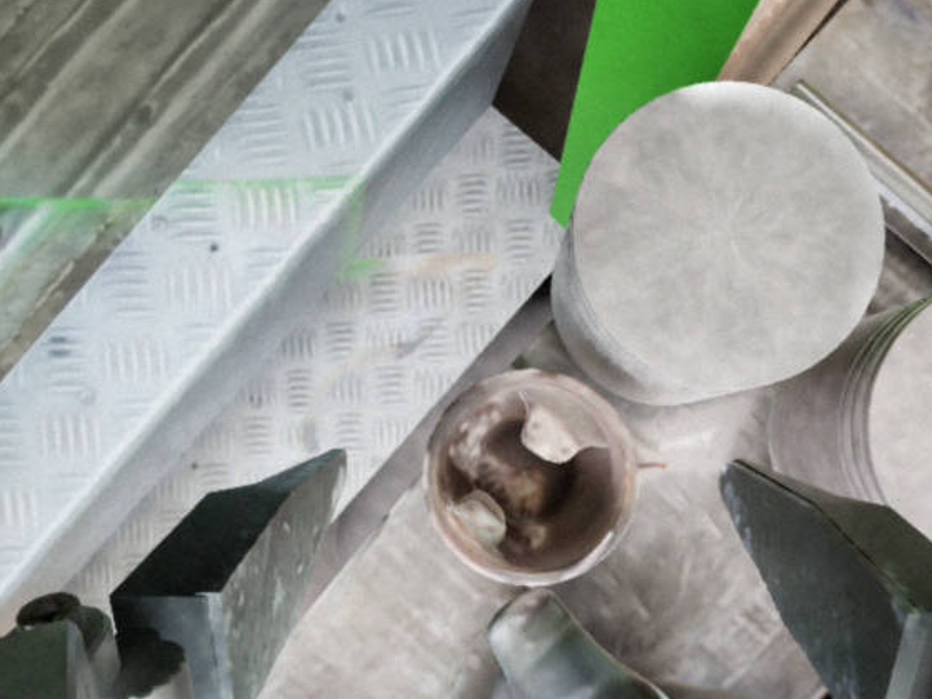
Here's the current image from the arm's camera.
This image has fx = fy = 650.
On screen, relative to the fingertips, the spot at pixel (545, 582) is lower.
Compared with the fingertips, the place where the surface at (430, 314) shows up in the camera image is higher.
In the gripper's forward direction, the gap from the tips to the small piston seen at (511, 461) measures 72 mm.
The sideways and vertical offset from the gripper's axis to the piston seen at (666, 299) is 33 mm to the right and 28 mm up.
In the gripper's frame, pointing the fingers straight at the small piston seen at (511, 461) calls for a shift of 3 mm to the left and 31 mm down.
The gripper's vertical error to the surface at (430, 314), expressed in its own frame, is 39 mm down.
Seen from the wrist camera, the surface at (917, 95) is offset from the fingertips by 136 mm to the right.
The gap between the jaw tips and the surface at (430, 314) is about 403 mm.
